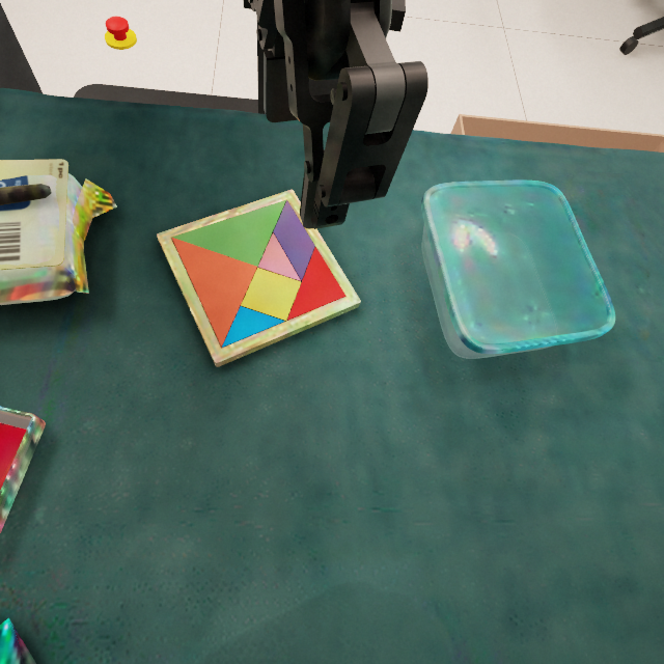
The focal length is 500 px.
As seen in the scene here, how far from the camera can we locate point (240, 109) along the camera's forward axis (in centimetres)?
120.7

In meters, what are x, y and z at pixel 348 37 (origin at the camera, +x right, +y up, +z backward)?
(0.005, 0.091, -0.153)

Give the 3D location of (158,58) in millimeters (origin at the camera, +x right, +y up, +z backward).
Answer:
(-534, 840, -1525)

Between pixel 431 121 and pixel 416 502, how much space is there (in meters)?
1.47

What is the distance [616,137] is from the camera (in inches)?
41.21

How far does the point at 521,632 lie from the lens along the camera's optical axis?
0.30m

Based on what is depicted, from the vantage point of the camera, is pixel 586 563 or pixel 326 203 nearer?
pixel 326 203

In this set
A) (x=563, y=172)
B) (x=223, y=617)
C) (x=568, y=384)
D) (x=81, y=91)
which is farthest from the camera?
(x=81, y=91)

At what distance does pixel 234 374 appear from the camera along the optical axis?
352mm

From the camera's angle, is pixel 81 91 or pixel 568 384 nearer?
pixel 568 384

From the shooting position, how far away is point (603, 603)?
12.49 inches

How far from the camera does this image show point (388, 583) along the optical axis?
307 millimetres

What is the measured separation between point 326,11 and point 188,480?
271mm

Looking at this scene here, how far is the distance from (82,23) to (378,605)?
6.130 ft

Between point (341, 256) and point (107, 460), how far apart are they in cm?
22.7

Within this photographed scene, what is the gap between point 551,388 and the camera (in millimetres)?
378

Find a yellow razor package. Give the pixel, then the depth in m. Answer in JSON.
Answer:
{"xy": [23, 167], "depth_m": 0.355}

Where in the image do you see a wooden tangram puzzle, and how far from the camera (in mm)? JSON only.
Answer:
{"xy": [164, 238], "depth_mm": 383}

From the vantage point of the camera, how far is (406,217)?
431 millimetres
